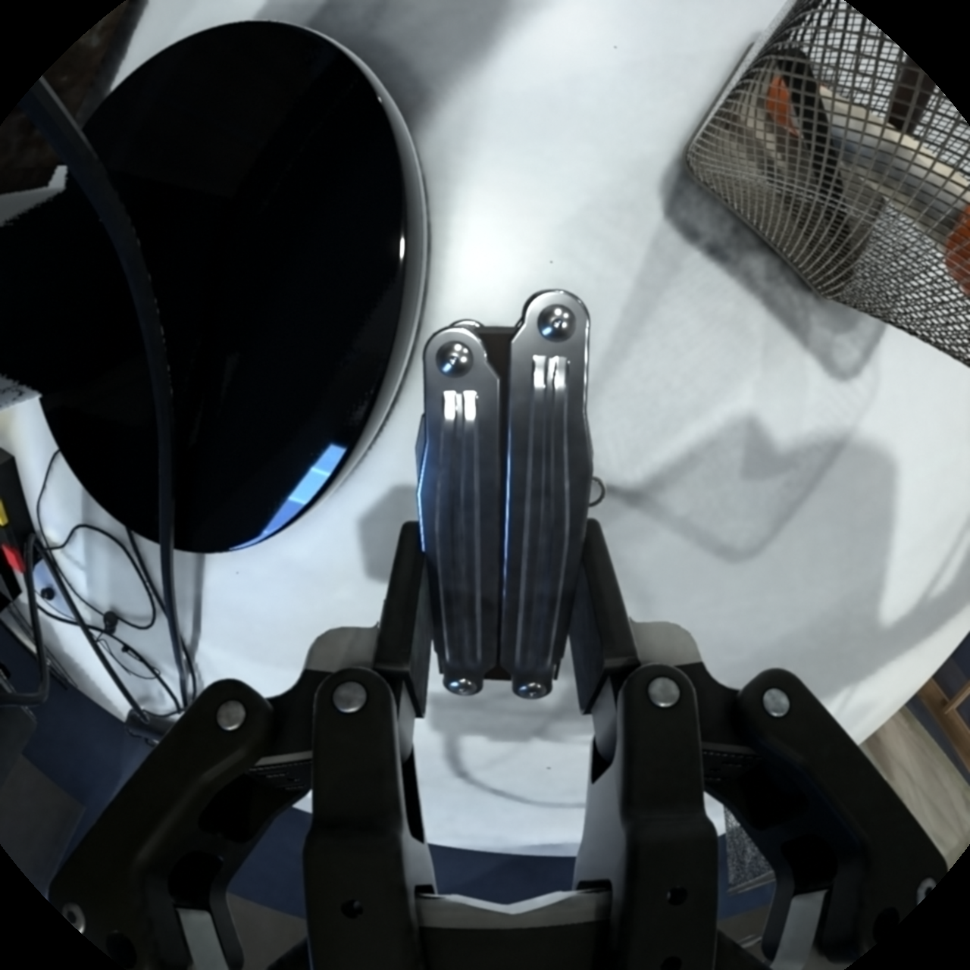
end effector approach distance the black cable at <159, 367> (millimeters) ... 20
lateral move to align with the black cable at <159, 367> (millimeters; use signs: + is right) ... -92
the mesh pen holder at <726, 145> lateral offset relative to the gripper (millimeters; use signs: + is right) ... 68
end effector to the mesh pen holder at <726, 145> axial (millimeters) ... 54
